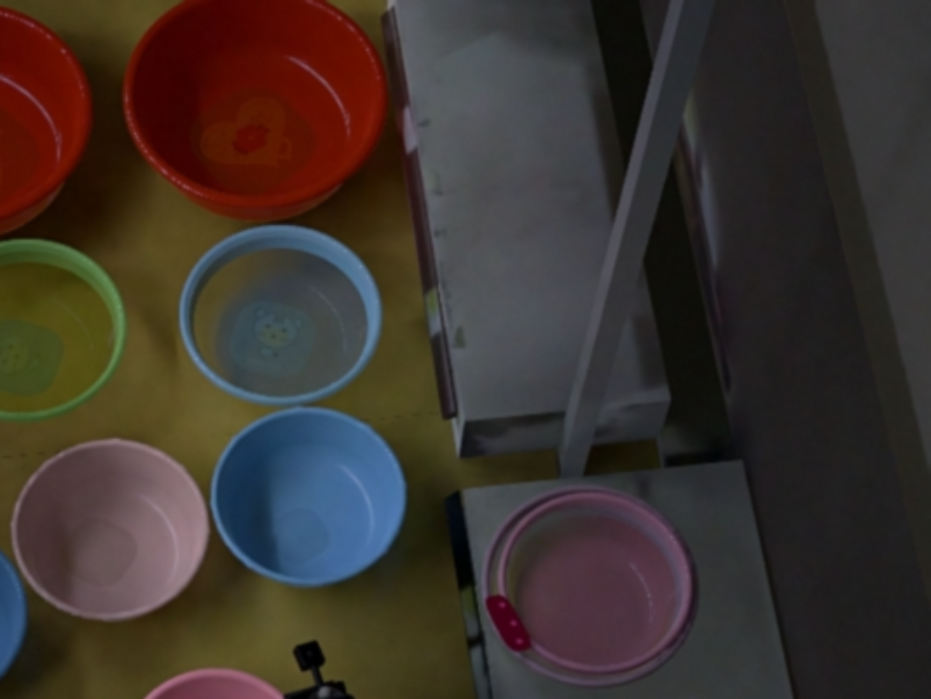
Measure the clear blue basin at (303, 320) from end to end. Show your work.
True span ≈ 37.1 cm
Edge pixels: (179, 316), (382, 316)
Apparent span = 382 - 179 = 203 px
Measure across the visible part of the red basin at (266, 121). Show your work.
True span ≈ 49.7 cm
Edge pixels: (124, 110), (387, 110)
Apparent span = 387 - 124 = 263 px
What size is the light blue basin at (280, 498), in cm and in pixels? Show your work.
True span ≈ 34.7 cm
Edge pixels: (211, 497), (406, 497)
Apparent span = 406 - 211 = 195 px
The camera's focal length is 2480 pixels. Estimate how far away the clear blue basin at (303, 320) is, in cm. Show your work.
Distance = focal length × true span / apparent span = 2480 × 37.1 / 203 = 453.2 cm
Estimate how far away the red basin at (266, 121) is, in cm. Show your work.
Distance = focal length × true span / apparent span = 2480 × 49.7 / 263 = 468.7 cm
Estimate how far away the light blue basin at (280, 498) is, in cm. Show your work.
Distance = focal length × true span / apparent span = 2480 × 34.7 / 195 = 441.3 cm
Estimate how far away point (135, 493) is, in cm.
453.2
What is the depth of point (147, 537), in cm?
450.7
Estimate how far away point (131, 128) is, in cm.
466.4
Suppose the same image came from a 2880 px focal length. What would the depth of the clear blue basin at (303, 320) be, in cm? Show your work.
Distance = focal length × true span / apparent span = 2880 × 37.1 / 203 = 526.3 cm
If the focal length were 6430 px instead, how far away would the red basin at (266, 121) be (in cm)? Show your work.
Distance = focal length × true span / apparent span = 6430 × 49.7 / 263 = 1215.1 cm
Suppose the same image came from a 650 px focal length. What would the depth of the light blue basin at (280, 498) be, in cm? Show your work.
Distance = focal length × true span / apparent span = 650 × 34.7 / 195 = 115.7 cm
